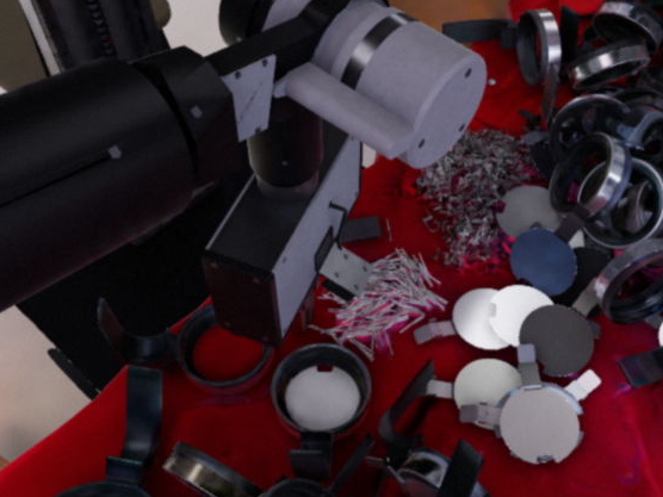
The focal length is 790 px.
<question>Which sits in front relative to the camera, the point at (556,402) or the handle ring at (655,29)?</question>
<answer>point at (556,402)</answer>
<question>the depth at the lid disc at (541,415) (cm)? Just the number.</question>
<answer>56.6</answer>
<question>Check which of the point at (197,87) and the point at (578,148) is farther from the camera.</question>
<answer>point at (578,148)</answer>
